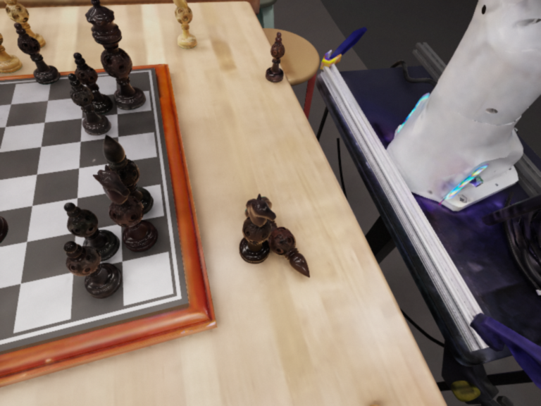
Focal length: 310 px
- farther from camera: the surface at (58, 96) or the surface at (20, 333)? Reply in plain English.
- For the surface at (58, 96) versus the surface at (20, 333), the deeper object is the surface at (58, 96).
- So how far away from us is the surface at (425, 351) in this picture? [cm] No need to be exact. Reply in plain English.
- The depth of the surface at (425, 351) is 121 cm.
- Which one is closer up, the surface at (339, 400) or the surface at (171, 223)? Reply in plain English.
- In the depth comparison of the surface at (339, 400) and the surface at (171, 223), the closer one is the surface at (339, 400).
- What depth does the camera see the surface at (195, 309) at? [cm] No need to be exact. Reply in plain English.
- In this image, the depth of the surface at (195, 309) is roughly 26 cm.
- What's the depth of the surface at (142, 70) in this frame? [cm] No need to be exact. Reply in plain English.
- In this image, the depth of the surface at (142, 70) is roughly 43 cm.
